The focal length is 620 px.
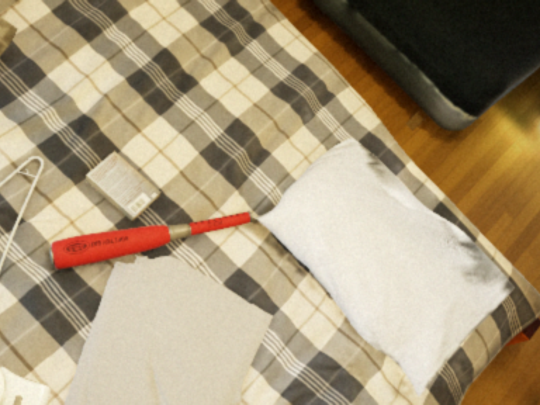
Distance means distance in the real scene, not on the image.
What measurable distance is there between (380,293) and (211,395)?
1.660 ft

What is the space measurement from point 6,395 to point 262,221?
0.990 metres

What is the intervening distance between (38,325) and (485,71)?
1.740 m

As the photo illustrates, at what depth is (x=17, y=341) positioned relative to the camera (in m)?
1.449

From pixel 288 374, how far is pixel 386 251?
0.406m

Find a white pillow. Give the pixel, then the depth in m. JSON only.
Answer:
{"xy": [363, 260], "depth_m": 1.642}

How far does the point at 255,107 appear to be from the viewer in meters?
1.848

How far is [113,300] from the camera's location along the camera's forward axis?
1.548m

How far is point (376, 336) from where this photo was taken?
1.650m

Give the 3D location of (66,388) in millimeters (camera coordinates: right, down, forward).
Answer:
(-477, 437, 1455)

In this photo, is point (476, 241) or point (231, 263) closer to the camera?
point (231, 263)

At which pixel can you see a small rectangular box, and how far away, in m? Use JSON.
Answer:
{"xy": [124, 180], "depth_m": 1.664}

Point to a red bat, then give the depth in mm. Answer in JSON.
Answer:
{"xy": [97, 248], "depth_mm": 1540}

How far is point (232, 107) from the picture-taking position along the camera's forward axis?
183.0cm

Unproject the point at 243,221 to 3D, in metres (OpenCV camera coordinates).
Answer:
(-0.071, 0.052, 1.708)

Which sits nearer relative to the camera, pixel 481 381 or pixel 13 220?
pixel 13 220

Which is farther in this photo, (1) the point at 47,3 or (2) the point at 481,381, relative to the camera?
(2) the point at 481,381

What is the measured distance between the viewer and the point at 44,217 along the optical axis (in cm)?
158.7

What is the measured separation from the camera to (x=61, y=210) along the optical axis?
5.276ft

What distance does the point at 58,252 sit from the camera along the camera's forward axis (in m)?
1.507
